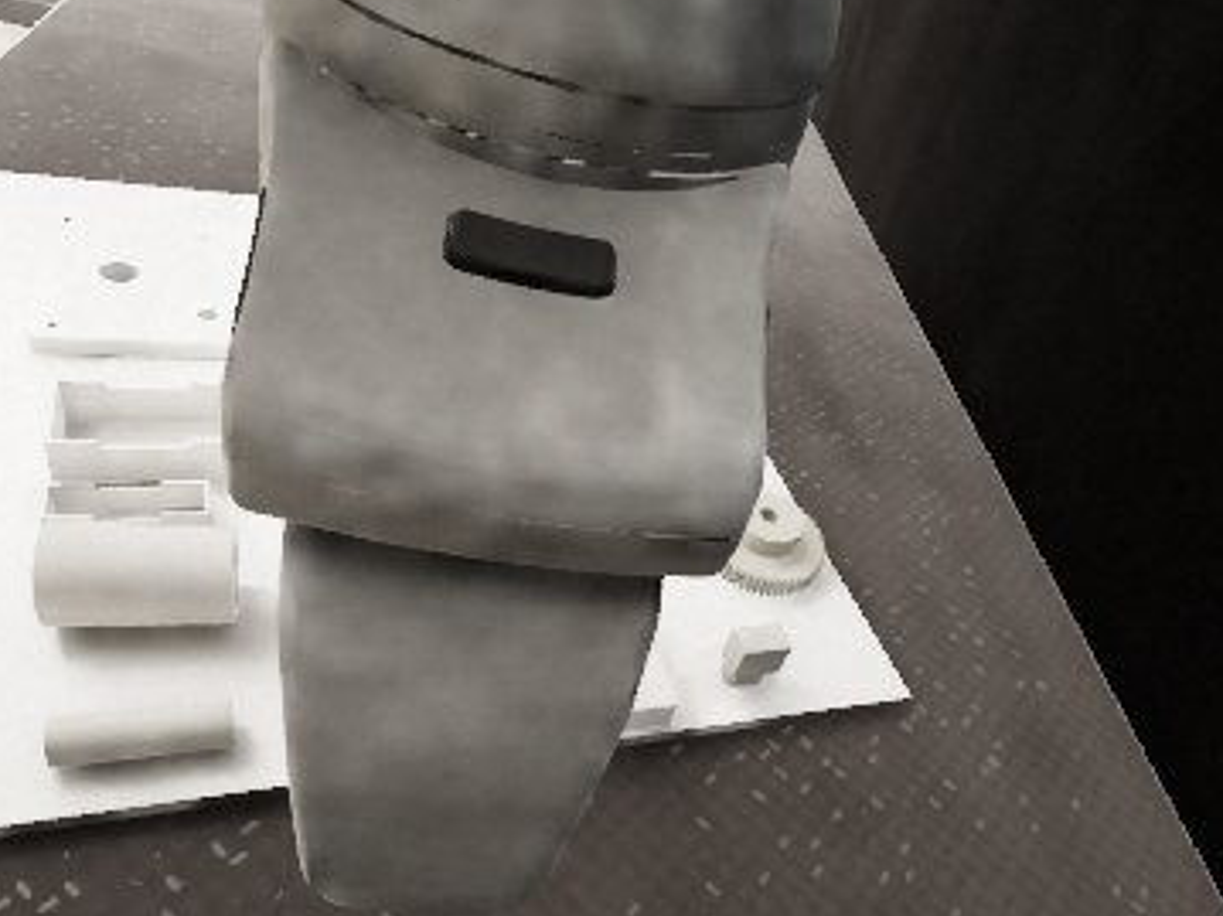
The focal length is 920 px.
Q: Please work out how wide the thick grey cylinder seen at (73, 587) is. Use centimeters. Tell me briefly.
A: Width-wise, the thick grey cylinder seen at (73, 587) comes in at 3.2 cm.
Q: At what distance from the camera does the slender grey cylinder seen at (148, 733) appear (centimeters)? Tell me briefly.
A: The slender grey cylinder seen at (148, 733) appears at a camera distance of 27.7 cm.
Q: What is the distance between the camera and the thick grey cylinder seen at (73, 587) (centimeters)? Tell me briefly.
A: The thick grey cylinder seen at (73, 587) has a depth from the camera of 29.0 cm.
